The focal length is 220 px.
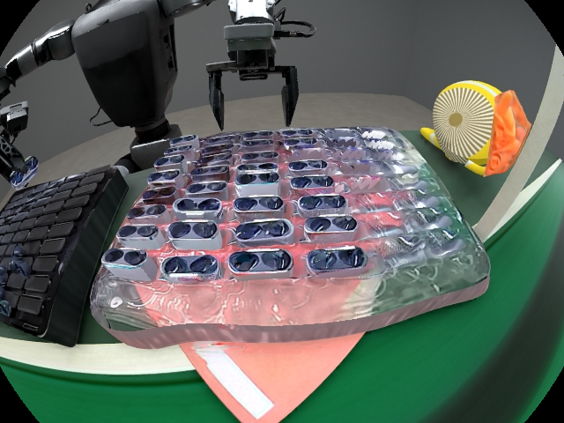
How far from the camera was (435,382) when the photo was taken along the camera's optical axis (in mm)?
145

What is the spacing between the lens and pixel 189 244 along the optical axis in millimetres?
207

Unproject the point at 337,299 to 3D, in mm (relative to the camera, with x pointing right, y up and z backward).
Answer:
(48, -75, -174)

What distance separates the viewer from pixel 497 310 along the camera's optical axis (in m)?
0.186

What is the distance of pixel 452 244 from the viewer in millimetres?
222

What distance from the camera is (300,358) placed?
17.4 cm

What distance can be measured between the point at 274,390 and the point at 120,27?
1.786 feet

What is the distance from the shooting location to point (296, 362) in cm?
17.1

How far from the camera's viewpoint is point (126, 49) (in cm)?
24.5

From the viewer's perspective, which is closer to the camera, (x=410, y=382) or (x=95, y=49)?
(x=410, y=382)

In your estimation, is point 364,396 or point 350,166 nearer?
point 364,396

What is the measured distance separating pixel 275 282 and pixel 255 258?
1.10 inches

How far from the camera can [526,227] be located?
290 mm

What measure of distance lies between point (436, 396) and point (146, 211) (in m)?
0.391

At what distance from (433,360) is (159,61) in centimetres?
61.4

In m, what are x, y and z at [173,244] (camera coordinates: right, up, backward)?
(-0.114, -0.034, -0.211)

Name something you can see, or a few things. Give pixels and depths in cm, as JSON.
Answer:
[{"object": "pink flat square", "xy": [263, 376], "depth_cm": 16.1}]

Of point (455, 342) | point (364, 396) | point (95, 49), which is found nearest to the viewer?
point (364, 396)
